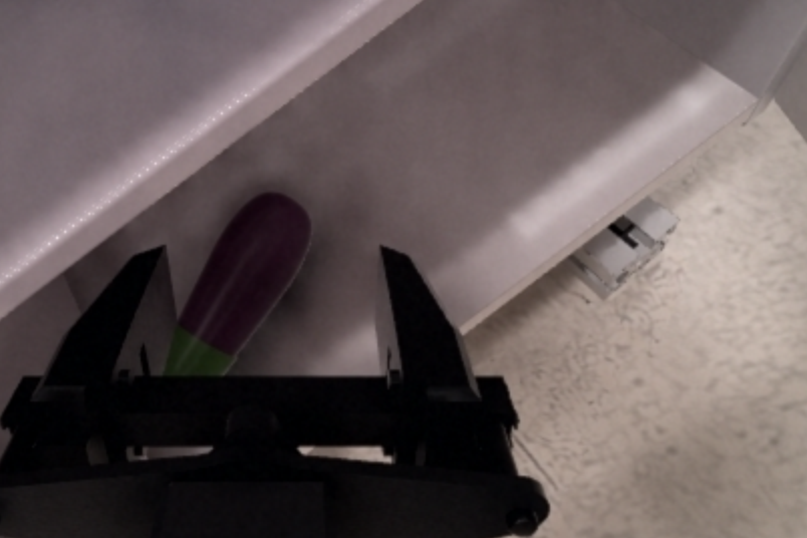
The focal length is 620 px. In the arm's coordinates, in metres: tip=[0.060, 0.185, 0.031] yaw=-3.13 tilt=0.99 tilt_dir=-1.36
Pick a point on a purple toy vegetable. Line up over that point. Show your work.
Purple toy vegetable: pixel (259, 278)
Going straight down, the gripper lands at: (329, 331)
Gap right in the image: about -0.017 m
Gap up in the image: about 0.013 m
Image right, in the arm's axes = (cos(yaw), sin(yaw)) = (cos(-3.13), sin(-3.13)) = (-1.000, -0.012)
Image up, in the arm's axes = (-sin(yaw), cos(yaw)) = (0.012, -1.000)
Move = gap right * image right + gap up * image up = -0.017 * (-1.000, -0.012) + 0.013 * (0.012, -1.000) = (0.017, -0.013) m
Goal = tip + move = (0.060, 0.185) + (0.017, -0.013) = (0.077, 0.172) m
Distance to move = sqrt(0.017^2 + (-0.013)^2) = 0.021 m
Lined up before the move (within 0.02 m)? 0.021 >= 0.02, so no
